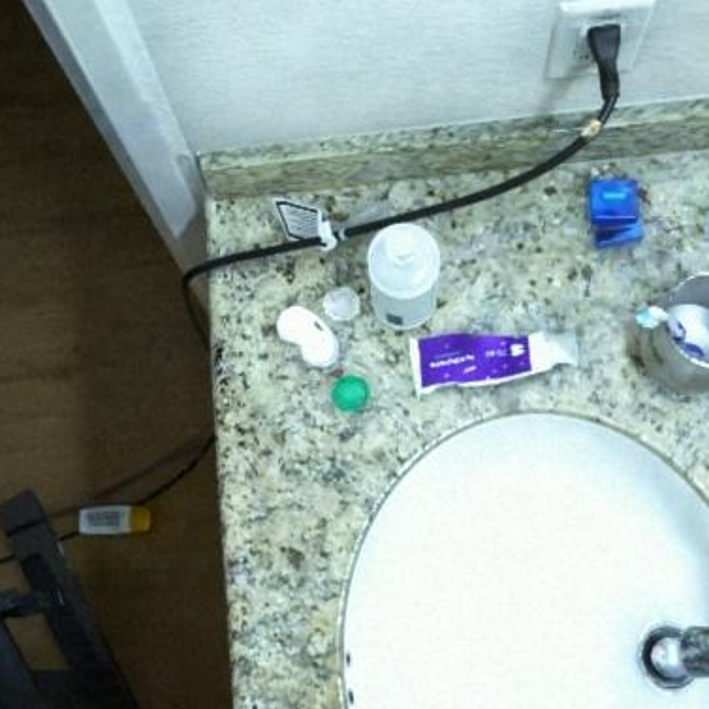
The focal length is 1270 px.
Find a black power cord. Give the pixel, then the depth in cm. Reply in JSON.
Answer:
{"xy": [600, 49], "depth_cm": 93.0}

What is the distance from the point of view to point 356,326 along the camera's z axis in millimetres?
1132

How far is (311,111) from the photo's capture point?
1043 mm

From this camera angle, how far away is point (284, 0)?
867 millimetres

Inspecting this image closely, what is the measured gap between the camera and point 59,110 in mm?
2105

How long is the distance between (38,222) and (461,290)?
1121mm

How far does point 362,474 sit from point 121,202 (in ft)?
3.59

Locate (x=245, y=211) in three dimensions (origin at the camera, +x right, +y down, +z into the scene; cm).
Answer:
(-10.1, -13.2, 116.3)

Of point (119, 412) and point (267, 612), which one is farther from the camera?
point (119, 412)

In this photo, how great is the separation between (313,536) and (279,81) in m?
0.39

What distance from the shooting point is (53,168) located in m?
2.08

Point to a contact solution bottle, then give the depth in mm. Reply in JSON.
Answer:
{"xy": [412, 288], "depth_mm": 1008}

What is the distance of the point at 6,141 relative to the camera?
2.10 metres

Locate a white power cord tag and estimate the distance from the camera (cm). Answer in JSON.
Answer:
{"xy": [311, 226], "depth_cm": 108.6}

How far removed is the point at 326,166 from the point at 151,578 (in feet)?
3.24

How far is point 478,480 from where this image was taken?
3.905 ft

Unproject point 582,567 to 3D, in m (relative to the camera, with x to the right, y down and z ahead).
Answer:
(0.215, 0.201, 1.217)

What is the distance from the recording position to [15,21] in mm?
2148

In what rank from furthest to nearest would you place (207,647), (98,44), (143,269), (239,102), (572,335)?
(143,269) > (207,647) > (572,335) > (239,102) > (98,44)

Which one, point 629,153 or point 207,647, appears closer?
point 629,153
